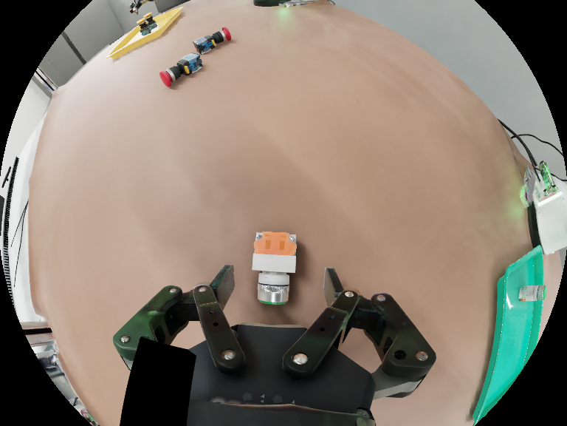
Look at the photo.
Taking depth into account, the button at (204, 47) and the yellow tray at (146, 38) are 381 millimeters apart.
The button at (204, 47) lies at roughly 289 millimeters from the camera.
Point (348, 332) sits 98 millimeters from the camera.
The depth at the yellow tray at (146, 38) is 354 millimeters.
Point (244, 95) and point (159, 245) differ in depth, and the closer of them is point (159, 245).
Measured from the camera, point (385, 234) is 195 millimeters away.
The Euclidean distance from point (334, 293) to point (159, 245) measures 194 millimeters.
Of the two, point (334, 293) and point (401, 115), the farther is point (401, 115).
